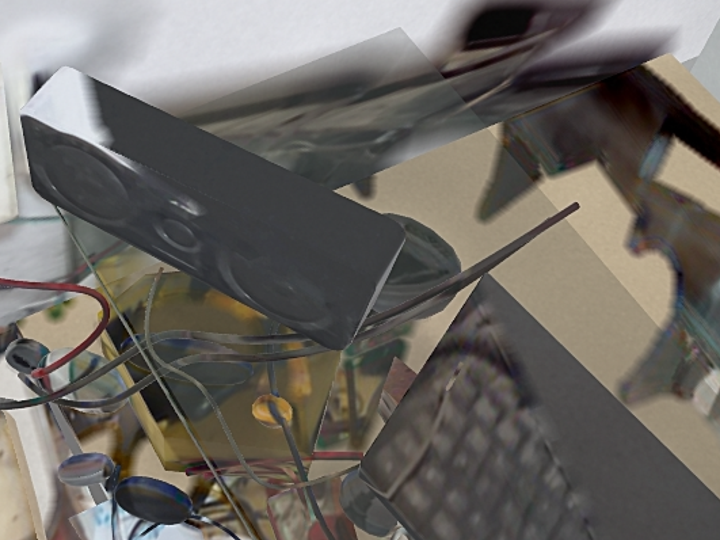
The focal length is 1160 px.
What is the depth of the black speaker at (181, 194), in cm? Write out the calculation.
Physical span ≈ 27.1 cm
Edges: (18, 113), (379, 293)
Span in pixels = √((379 - 18)² + (293 - 113)²) = 403 px
Depth = focal length · physical span / span in pixels = 1160 · 27.1 / 403 = 78.0 cm
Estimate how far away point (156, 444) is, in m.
0.982
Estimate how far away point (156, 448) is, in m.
0.990
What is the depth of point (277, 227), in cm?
72.6
